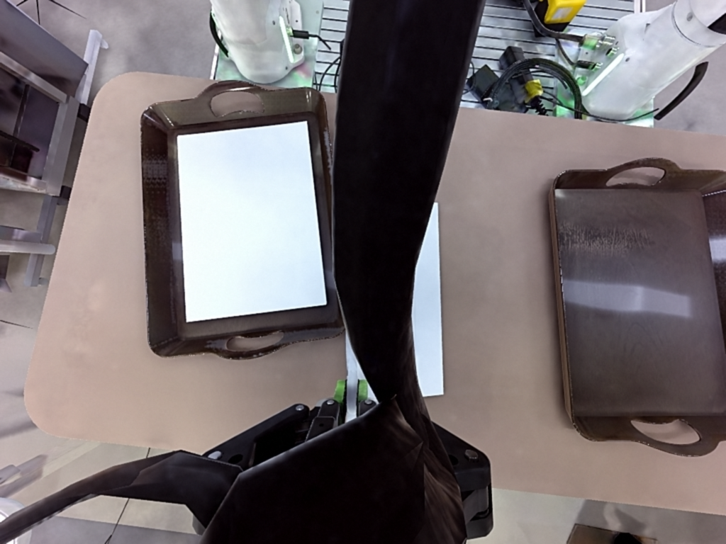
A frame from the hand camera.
What's the range from the camera to the handheld enabling switch at (524,99)?
Answer:
48.7 cm or so.
What's the range from the camera to the surface at (544,469)?
Answer:
31.8 cm or so.
What's the range from the camera to the surface at (118,201)?
Answer:
35.0 cm or so.
